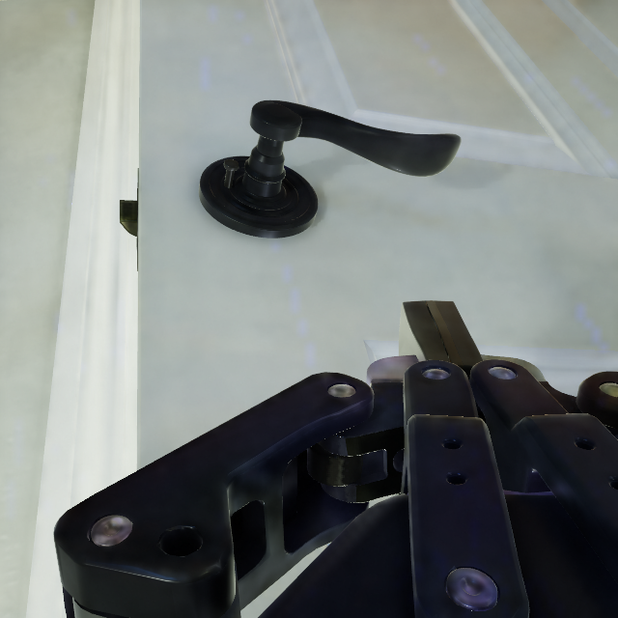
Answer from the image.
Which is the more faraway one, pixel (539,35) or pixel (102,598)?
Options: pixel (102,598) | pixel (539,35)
pixel (539,35)
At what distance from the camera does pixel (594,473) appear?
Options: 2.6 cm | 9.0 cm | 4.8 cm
9.0 cm
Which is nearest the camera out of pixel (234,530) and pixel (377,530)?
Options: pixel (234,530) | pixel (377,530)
pixel (377,530)
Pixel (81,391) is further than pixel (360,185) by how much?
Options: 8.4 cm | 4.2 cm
8.4 cm
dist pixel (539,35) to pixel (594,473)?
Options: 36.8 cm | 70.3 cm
70.3 cm
